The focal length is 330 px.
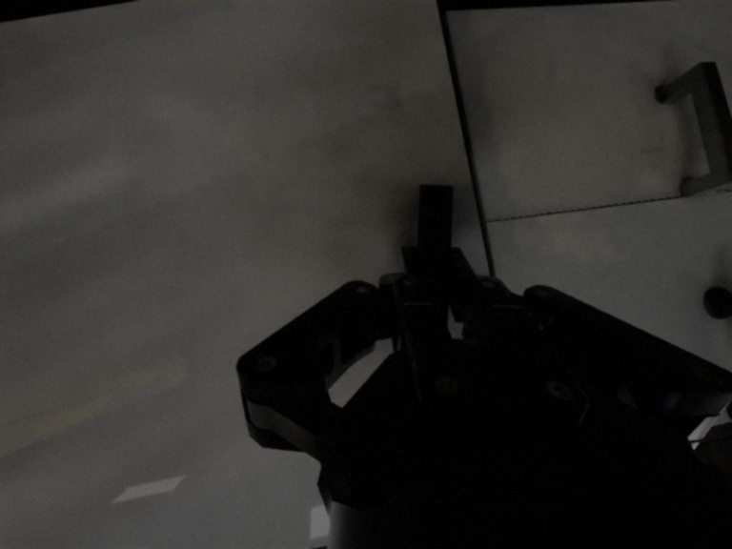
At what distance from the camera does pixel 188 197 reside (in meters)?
0.195

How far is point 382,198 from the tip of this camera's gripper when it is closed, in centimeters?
4.9

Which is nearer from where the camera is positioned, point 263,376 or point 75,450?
point 263,376

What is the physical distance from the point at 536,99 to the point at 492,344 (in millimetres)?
230

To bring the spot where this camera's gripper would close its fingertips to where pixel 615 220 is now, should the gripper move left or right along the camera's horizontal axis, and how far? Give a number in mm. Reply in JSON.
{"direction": "right", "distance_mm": 150}

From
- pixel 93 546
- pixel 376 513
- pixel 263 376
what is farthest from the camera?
pixel 93 546

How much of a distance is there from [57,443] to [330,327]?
193mm

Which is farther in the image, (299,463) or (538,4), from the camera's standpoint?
(538,4)

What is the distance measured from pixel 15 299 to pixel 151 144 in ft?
0.387

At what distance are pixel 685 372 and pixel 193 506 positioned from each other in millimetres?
222

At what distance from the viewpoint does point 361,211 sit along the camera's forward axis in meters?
0.192

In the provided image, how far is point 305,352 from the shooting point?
0.091m

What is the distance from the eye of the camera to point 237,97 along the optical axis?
20.0 centimetres

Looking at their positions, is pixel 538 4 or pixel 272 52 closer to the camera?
pixel 272 52

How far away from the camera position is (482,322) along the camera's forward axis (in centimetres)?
11.4

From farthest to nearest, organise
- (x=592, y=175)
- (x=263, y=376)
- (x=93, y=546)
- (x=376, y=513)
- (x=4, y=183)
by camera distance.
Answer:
(x=592, y=175), (x=4, y=183), (x=93, y=546), (x=263, y=376), (x=376, y=513)

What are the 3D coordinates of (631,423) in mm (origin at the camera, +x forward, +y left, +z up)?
(76, -61, -34)

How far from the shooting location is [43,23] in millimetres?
208

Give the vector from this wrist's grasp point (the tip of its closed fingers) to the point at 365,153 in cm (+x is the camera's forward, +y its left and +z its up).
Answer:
(2.2, 3.3, 6.6)

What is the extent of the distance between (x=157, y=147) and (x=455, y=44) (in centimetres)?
21.8

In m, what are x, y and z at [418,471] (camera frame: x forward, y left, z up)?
(0.064, -0.010, -0.038)

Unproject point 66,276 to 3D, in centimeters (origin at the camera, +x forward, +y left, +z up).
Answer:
(19.1, 17.3, -0.1)

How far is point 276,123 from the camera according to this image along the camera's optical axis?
198mm

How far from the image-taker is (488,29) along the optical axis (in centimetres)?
25.0

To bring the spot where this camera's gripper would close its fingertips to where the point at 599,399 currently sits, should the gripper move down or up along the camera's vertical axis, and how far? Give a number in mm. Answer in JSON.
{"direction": "down", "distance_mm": 36}

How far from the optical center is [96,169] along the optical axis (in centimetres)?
19.7

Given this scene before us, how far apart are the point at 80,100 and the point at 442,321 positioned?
0.253 metres
